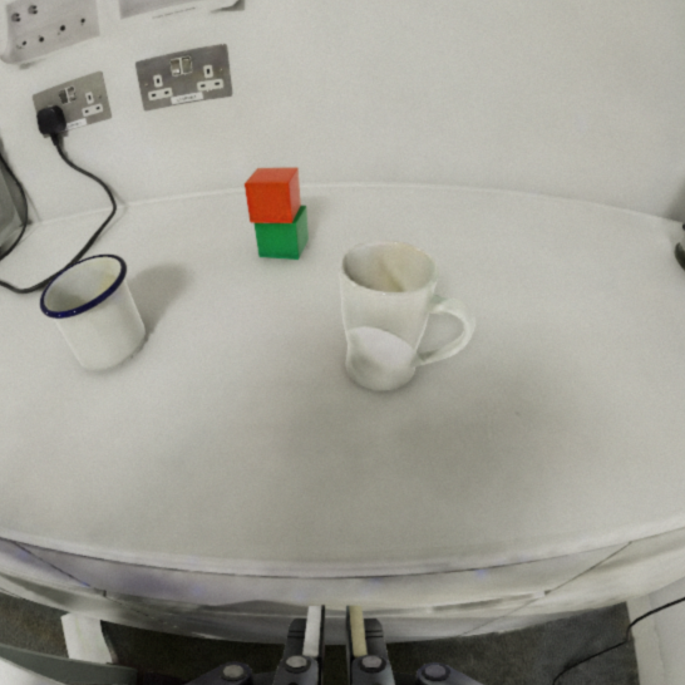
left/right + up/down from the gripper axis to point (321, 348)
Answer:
left 13 mm, up 132 mm
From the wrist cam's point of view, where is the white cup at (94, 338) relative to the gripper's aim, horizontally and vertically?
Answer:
left 219 mm, up 140 mm
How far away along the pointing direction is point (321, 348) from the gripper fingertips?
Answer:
227 mm
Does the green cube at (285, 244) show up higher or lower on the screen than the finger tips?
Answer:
higher
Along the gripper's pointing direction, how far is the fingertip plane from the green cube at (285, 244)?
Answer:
307 mm
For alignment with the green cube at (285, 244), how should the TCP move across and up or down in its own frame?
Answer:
left 59 mm, up 260 mm
